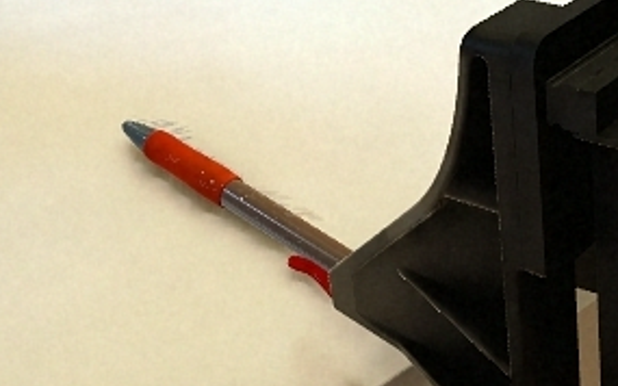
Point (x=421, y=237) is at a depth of 27.7 cm.
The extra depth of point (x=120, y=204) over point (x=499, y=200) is 15.9 cm.
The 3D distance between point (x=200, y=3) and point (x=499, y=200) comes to 29.2 cm.
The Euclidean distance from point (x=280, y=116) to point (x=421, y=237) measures 16.1 cm.
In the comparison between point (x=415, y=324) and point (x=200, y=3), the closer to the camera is point (x=415, y=324).
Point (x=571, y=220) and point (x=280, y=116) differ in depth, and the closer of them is point (x=571, y=220).
